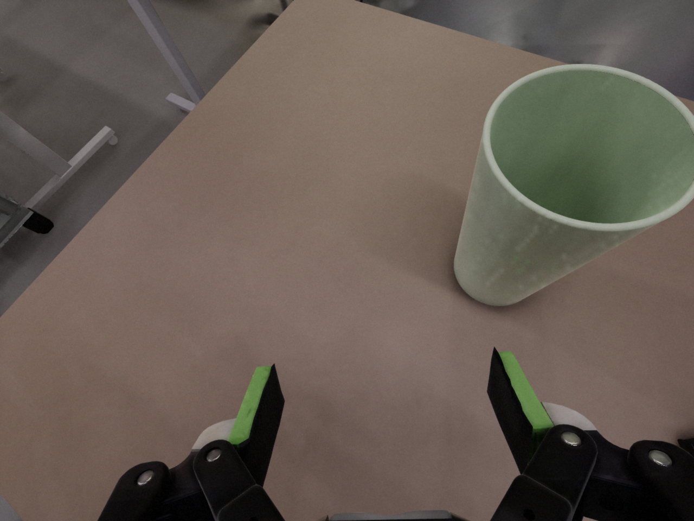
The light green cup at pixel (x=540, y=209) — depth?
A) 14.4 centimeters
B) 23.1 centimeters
A
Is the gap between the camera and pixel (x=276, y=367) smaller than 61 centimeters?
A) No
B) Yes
B
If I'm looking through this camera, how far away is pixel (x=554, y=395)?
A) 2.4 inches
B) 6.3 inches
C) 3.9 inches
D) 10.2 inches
D
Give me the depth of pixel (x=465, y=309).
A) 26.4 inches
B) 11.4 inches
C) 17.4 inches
B
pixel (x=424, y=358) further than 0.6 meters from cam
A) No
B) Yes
A
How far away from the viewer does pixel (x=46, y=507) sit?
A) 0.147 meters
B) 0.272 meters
B
